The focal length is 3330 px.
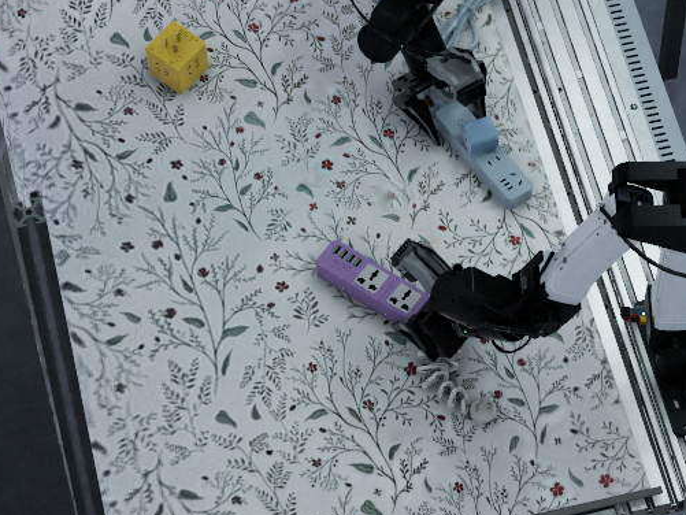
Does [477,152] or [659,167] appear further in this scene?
[477,152]

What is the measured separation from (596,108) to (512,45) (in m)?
0.159

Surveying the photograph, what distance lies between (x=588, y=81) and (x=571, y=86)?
24 mm

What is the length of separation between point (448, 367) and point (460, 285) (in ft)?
0.647

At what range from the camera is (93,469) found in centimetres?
364.3

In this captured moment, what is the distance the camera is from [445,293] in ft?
13.348

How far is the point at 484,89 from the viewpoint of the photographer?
4.310 m

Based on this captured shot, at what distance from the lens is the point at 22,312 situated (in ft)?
16.970

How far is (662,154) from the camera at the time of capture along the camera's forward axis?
4.423 metres

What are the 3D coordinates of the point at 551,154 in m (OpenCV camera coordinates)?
(0.277, -0.138, 4.439)

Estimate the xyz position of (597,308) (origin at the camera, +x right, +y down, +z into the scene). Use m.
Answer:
(0.330, 0.066, 4.310)

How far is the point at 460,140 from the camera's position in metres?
4.393

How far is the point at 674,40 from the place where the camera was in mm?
5308

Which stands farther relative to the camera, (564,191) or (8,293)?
(8,293)

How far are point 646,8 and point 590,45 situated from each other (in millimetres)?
978

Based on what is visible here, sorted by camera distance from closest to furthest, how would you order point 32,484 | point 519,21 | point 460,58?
1. point 460,58
2. point 519,21
3. point 32,484

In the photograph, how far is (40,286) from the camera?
332.9cm
